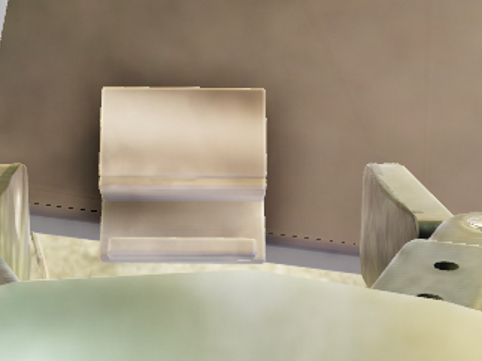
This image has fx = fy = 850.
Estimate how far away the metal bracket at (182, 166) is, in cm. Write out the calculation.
True size: about 4.5 cm
Edges: (181, 263), (183, 88)
Size in the image = sqrt((183 - 181)^2 + (263 - 88)^2) = 175 px
Distance from the camera = focal length * true size / size in the image = 850 * 4.5 / 175 = 21.9 cm
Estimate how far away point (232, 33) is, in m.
0.256
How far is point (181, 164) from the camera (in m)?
0.219
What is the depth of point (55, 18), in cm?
25.8
